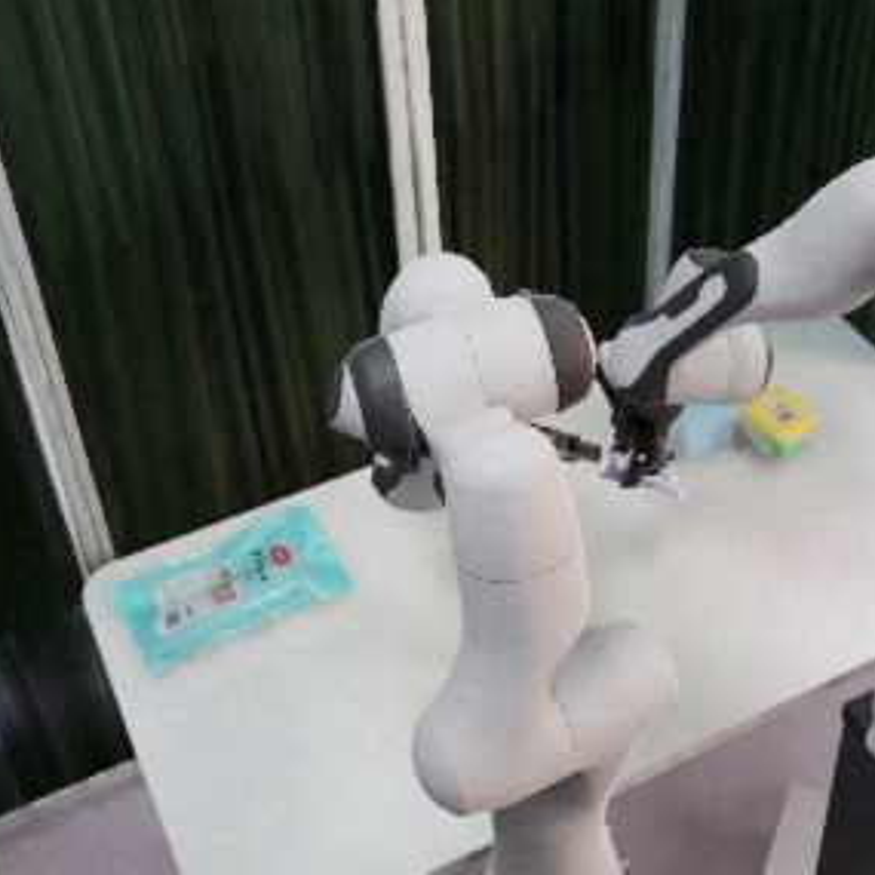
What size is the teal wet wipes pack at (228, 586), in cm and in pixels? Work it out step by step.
Physical span ≈ 27.8 cm
Edges: (128, 632), (330, 541)
Apparent span = √((330 - 128)² + (632 - 541)²) = 222 px
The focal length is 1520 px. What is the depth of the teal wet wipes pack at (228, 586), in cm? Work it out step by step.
Depth = focal length · physical span / apparent span = 1520 · 27.8 / 222 = 190.3 cm
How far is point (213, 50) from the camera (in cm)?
181.5
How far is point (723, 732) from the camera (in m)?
1.765
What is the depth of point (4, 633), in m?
2.183
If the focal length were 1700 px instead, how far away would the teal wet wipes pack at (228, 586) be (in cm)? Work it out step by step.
Depth = focal length · physical span / apparent span = 1700 · 27.8 / 222 = 212.9 cm
